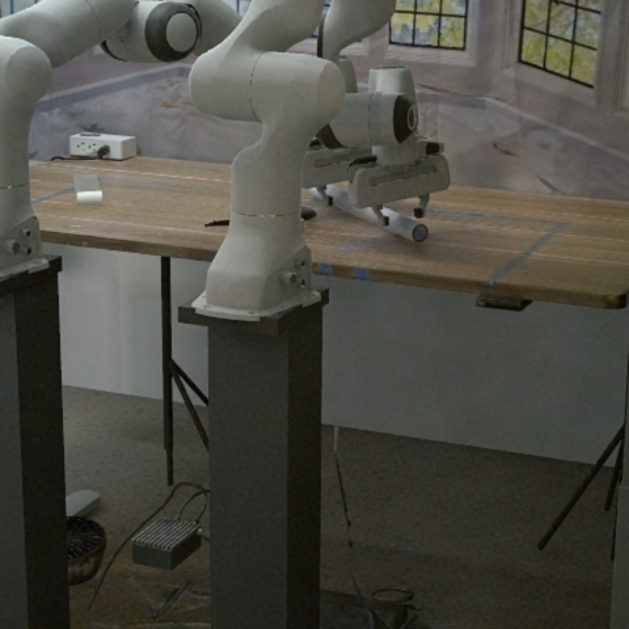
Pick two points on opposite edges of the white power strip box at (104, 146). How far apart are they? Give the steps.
Physical size ≈ 15.5 cm
Opposite edges: (69, 143), (136, 149)
Size in the image = √((136 − 69)² + (149 − 143)²) = 67 px
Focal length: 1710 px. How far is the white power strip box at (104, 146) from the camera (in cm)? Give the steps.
Depth = focal length × physical size / size in the image = 1710 × 15.5 / 67 = 395.6 cm
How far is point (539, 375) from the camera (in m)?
4.50
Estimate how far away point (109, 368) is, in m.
5.03
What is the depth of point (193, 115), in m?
3.90
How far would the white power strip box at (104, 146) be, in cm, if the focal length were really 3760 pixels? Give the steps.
Depth = focal length × physical size / size in the image = 3760 × 15.5 / 67 = 869.9 cm
